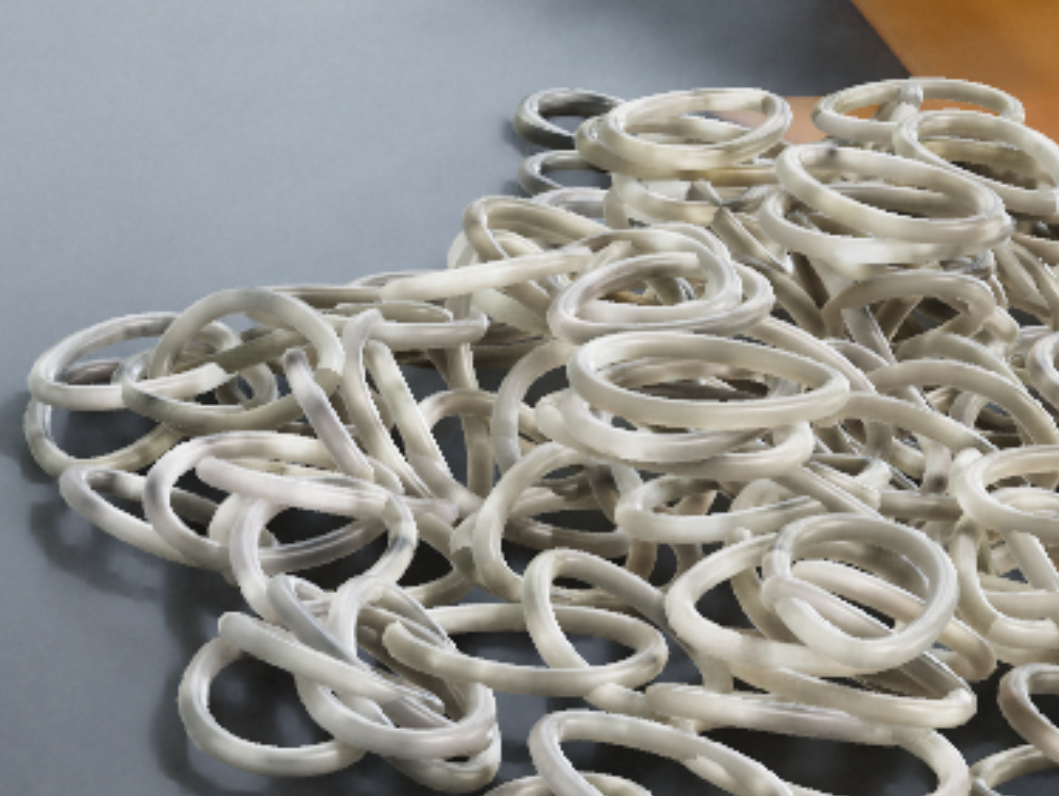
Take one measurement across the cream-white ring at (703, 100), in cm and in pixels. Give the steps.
True size ≈ 2.5 cm
Edges: (597, 128), (787, 128)
Apparent size = 787 - 597 = 190 px
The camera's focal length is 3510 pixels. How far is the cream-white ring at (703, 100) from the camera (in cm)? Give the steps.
Depth = focal length · true size / apparent size = 3510 · 2.5 / 190 = 46.2 cm
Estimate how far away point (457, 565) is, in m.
0.39
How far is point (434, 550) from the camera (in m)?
0.41
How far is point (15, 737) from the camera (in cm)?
36.5
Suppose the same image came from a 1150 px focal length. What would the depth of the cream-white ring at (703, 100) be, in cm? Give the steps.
Depth = focal length · true size / apparent size = 1150 · 2.5 / 190 = 15.1 cm
